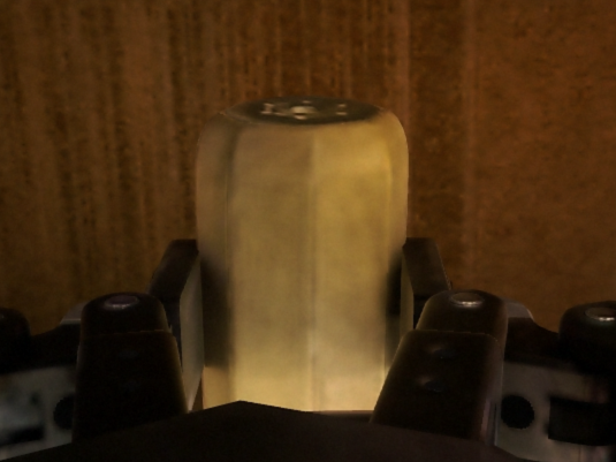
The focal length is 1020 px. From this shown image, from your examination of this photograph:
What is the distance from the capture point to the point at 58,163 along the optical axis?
1.039 metres

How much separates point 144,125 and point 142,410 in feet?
3.076

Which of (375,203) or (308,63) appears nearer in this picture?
(375,203)

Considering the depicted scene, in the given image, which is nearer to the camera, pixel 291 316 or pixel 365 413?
pixel 365 413

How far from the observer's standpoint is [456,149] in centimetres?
101.2

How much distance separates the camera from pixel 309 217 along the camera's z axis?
163mm

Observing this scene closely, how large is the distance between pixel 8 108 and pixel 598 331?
96.2 centimetres

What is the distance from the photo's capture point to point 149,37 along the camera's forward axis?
99.4cm

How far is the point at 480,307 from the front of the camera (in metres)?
0.143

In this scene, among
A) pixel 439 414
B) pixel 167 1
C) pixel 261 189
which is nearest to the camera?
pixel 439 414

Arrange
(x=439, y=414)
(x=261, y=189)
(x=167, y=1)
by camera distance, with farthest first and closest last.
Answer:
(x=167, y=1) → (x=261, y=189) → (x=439, y=414)

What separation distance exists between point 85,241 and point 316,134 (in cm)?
93.2

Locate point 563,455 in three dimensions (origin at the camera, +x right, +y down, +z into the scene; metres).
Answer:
(0.036, 0.031, 0.142)

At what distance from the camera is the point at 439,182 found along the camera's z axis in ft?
3.360

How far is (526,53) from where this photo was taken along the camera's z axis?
0.979m

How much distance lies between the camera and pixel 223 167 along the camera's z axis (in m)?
0.167

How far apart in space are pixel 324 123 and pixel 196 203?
30mm

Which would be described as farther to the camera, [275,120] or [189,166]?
[189,166]

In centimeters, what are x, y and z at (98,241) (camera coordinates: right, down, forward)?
(-21.8, 1.1, 106.4)

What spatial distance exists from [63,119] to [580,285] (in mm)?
555

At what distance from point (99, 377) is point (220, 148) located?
0.064 meters

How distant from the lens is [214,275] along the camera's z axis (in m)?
0.176

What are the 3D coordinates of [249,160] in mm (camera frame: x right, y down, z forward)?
(-9, -11, 164)
